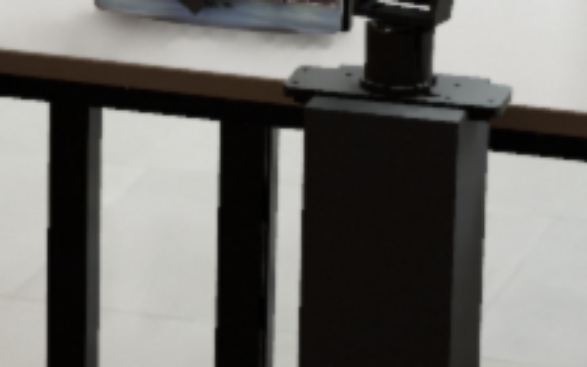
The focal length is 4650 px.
### I want to know how far the spot at (192, 24) is from the camera. Report lengths in centimetres.
451

### Tell me how far it is between the spot at (583, 158) and the spot at (111, 74). Report lengths in centimetres.
45

### quick check: the spot at (462, 321) or the spot at (95, 116) closer to cam?
spot at (462, 321)

### how far away is the spot at (205, 116) from the camera in this shot
Report lengths in centimetres.
443

### What is the depth value of the spot at (111, 74)? Report lengths in centimetres.
439

### What's the distance to the spot at (583, 158) from the camera position? Report lengths in centimetres.
434

### What's the length of the vector from the spot at (192, 24) to the spot at (381, 213)? Report lengths in centimetres.
44

### Camera-to-spot at (381, 213) range? Report lengths in centimetres.
414

